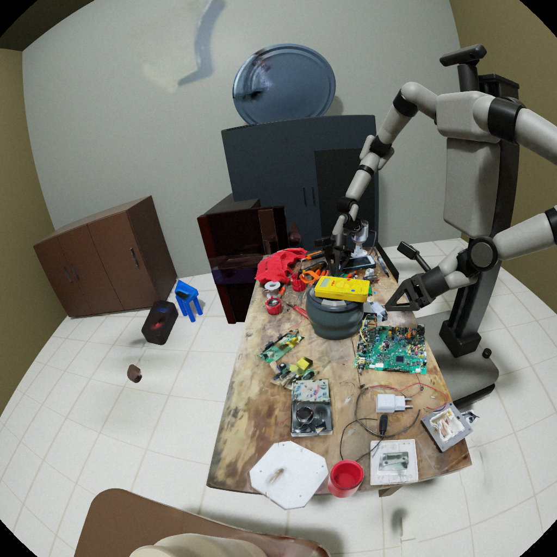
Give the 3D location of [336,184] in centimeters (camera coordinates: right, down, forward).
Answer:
(33.0, -52.9, 134.1)

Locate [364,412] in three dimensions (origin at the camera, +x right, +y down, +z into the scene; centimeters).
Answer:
(18.0, 27.9, 45.9)

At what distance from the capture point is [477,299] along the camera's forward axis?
72.1 cm

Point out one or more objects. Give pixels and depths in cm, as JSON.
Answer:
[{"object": "red cylinder", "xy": [340, 484], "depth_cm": 33.3}, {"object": "open black box", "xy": [306, 416], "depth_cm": 45.2}, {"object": "large green circuit board", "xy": [387, 348], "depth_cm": 59.0}, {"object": "white octagonal plate", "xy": [300, 479], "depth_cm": 35.6}, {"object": "red cloth", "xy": [279, 262], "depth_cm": 94.5}, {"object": "white square plate", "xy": [391, 466], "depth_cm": 33.4}]

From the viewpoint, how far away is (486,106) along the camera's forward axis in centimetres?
29.2

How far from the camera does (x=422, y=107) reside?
1.865ft

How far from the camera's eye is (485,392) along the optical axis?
0.75m

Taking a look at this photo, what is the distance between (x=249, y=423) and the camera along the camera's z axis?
47.6cm

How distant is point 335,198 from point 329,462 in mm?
1306

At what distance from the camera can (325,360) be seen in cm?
60.1

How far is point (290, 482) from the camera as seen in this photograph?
35.2 cm

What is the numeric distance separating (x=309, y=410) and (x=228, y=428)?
17.6 cm

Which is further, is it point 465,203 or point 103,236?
point 103,236

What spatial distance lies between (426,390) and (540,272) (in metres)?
1.79

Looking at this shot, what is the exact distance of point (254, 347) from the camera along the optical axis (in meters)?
0.67

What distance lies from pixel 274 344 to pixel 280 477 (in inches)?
14.11

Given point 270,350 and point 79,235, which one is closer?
point 270,350

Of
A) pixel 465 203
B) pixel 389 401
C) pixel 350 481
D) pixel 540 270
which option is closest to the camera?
pixel 350 481
